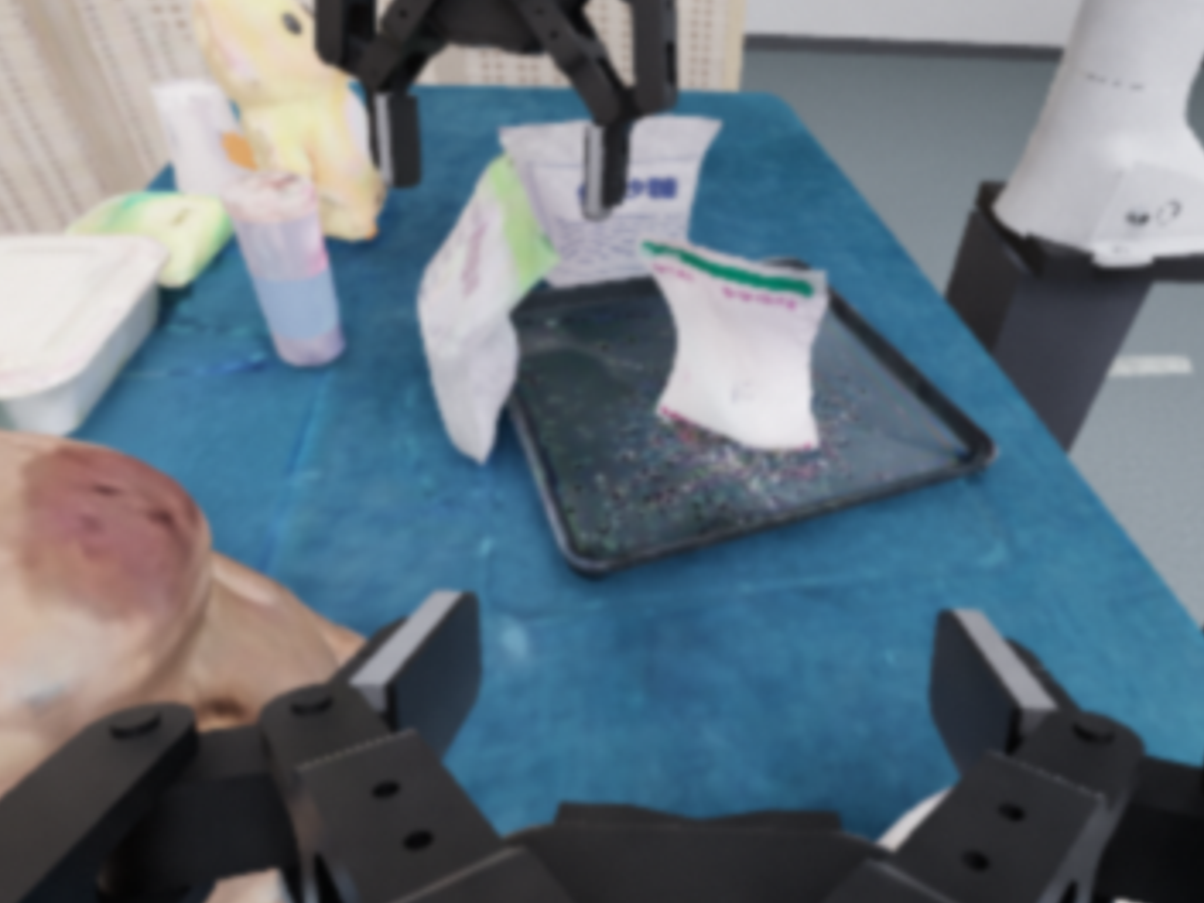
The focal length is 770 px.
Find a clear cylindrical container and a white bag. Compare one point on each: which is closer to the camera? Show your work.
Clear cylindrical container: pixel (306, 278), depth ≈ 49.1 cm
White bag: pixel (507, 230), depth ≈ 42.7 cm
Comparison: 42.7 < 49.1
Answer: white bag
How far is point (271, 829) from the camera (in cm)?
9.6
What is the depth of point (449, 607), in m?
0.133
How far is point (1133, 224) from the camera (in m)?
0.707
